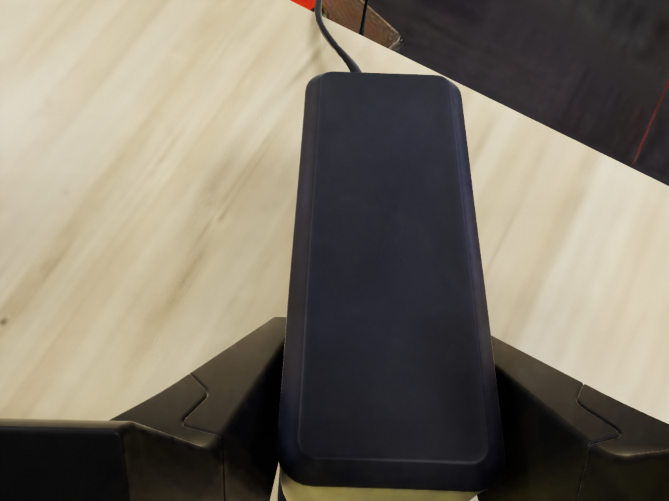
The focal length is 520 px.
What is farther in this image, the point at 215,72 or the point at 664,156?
the point at 664,156

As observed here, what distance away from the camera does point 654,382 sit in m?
0.156

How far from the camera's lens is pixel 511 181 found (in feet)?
0.566

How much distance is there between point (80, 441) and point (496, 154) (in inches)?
6.41

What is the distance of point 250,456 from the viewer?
72 mm

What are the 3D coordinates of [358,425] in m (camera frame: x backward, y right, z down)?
(-0.067, 0.003, 0.022)

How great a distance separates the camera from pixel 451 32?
120.4cm

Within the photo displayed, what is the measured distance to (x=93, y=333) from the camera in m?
0.153

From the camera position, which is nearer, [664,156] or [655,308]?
[655,308]

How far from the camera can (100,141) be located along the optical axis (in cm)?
17.0

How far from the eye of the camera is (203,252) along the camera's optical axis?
0.529 ft

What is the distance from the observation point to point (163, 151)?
170 millimetres

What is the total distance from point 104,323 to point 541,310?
131 mm

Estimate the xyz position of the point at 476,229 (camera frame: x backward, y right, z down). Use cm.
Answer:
(-8.6, 2.3, -0.3)

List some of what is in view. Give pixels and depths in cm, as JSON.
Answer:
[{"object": "black power adapter", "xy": [396, 164], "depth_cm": 8.8}]

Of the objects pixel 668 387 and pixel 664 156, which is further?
pixel 664 156

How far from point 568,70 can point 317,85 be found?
126.5cm

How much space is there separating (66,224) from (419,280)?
5.05 inches
